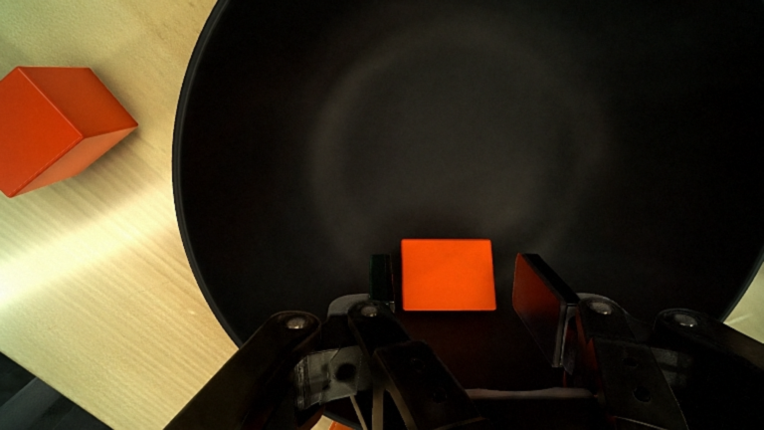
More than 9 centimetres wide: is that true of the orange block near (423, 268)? No.
